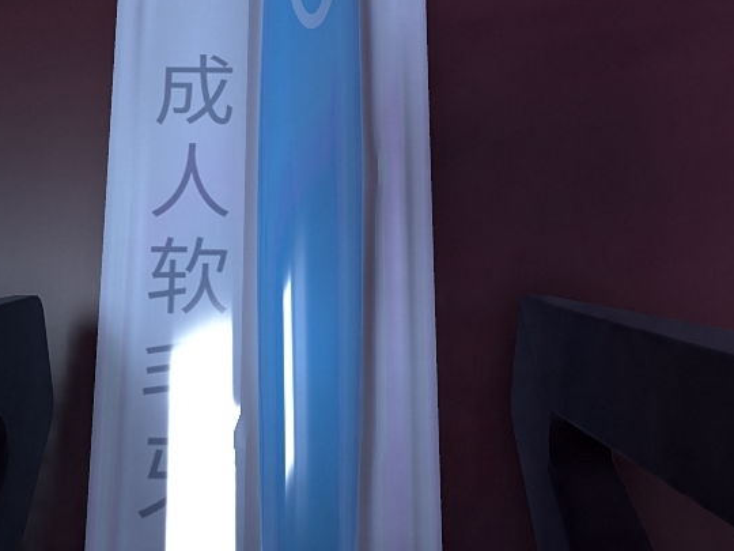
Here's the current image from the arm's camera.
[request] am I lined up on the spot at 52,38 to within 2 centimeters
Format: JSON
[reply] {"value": false}
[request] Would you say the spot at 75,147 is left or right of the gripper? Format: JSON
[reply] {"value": "left"}
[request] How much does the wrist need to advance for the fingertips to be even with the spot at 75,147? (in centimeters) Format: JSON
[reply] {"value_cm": 2.5}
